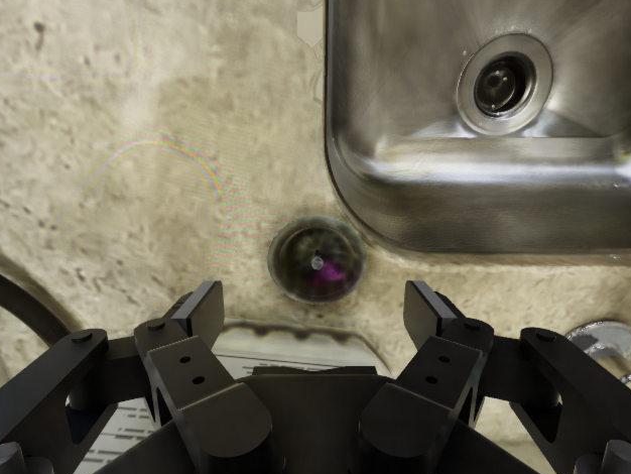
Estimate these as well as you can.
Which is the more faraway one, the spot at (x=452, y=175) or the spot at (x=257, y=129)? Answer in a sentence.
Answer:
That would be the spot at (x=452, y=175).
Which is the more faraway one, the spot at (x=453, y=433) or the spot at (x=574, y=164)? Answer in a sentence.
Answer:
That would be the spot at (x=574, y=164).
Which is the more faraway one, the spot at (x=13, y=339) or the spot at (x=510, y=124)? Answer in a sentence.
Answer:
That would be the spot at (x=510, y=124).
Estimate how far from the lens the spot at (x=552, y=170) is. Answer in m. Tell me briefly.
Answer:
Close to 0.338 metres.
